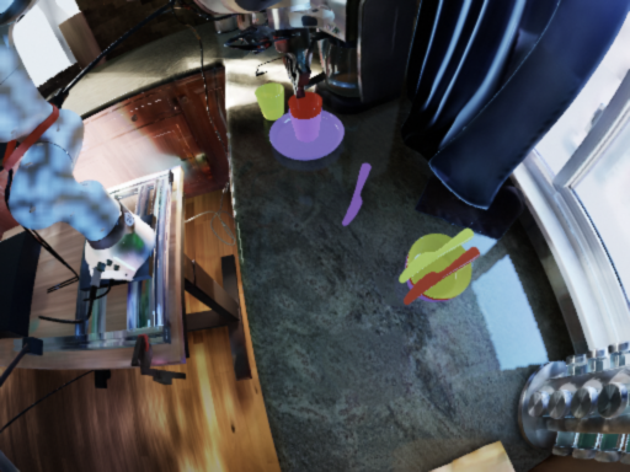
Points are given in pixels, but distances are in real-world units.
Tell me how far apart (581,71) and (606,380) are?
436 mm

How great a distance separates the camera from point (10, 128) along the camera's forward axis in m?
0.229

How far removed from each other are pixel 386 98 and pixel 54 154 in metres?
0.805

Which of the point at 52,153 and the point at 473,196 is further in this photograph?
the point at 473,196

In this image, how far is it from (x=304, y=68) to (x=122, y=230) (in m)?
0.516

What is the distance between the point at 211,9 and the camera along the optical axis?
16.32 inches

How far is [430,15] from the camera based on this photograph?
57.5 cm

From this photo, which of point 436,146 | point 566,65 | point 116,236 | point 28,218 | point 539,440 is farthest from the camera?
point 436,146

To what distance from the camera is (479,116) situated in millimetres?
454

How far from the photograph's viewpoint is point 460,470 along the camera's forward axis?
0.300 m

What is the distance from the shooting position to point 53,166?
32.4cm

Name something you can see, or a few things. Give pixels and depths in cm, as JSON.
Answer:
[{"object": "yellow-green cup", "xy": [268, 101], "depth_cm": 67.2}, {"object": "red-orange utensil", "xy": [431, 282], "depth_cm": 44.4}, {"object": "red cup", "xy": [305, 105], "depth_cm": 65.3}, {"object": "purple plate", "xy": [283, 129], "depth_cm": 72.0}, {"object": "purple utensil", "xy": [362, 177], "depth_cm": 62.5}]

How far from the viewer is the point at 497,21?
14.28 inches

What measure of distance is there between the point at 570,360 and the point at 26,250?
1.479 m

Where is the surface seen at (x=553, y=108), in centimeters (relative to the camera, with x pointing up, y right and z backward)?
(19.0, 35.6, -30.1)

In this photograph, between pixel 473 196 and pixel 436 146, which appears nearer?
pixel 473 196

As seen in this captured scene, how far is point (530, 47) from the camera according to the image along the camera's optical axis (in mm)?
323

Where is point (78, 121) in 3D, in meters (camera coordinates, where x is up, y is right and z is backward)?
(0.221, -0.455, -0.396)
